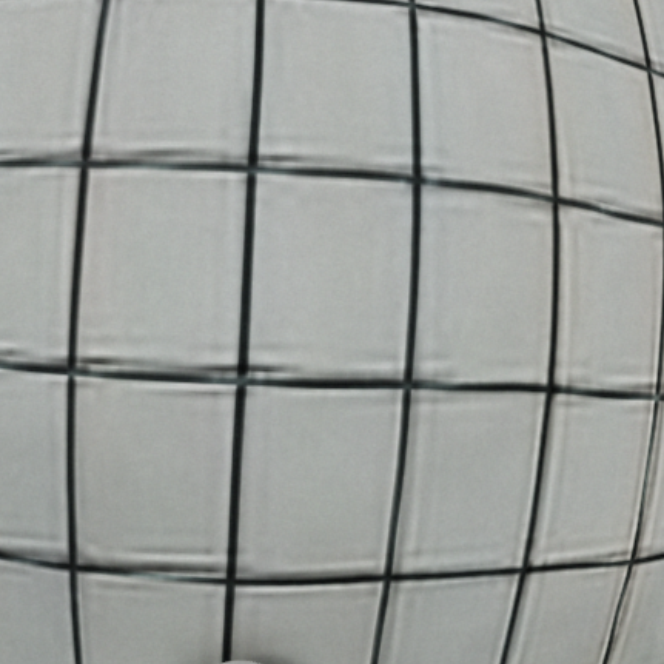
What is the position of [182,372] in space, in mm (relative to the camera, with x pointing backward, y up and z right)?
(-121, -9, -32)

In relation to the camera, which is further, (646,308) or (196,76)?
(646,308)

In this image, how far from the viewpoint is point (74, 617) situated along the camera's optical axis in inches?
4.58

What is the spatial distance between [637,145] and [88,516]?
0.558 ft

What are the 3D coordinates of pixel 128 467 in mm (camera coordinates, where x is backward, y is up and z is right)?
(-119, -30, -44)

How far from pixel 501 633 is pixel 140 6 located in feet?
0.59

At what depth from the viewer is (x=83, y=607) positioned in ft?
0.38

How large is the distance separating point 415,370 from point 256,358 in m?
0.04

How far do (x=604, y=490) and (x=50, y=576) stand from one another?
0.14m

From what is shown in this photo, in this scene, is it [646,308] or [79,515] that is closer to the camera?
[79,515]

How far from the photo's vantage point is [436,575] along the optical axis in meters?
0.13

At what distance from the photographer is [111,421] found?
0.387ft

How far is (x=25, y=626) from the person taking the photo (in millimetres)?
114

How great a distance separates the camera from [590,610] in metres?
0.14

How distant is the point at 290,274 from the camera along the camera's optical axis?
0.410ft

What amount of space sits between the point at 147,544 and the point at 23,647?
0.04 m

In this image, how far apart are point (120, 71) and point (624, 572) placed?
18.5 centimetres

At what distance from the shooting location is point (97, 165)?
0.384 ft

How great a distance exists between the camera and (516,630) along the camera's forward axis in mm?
137

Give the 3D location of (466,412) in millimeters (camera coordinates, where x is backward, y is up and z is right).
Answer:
(-133, -18, 32)
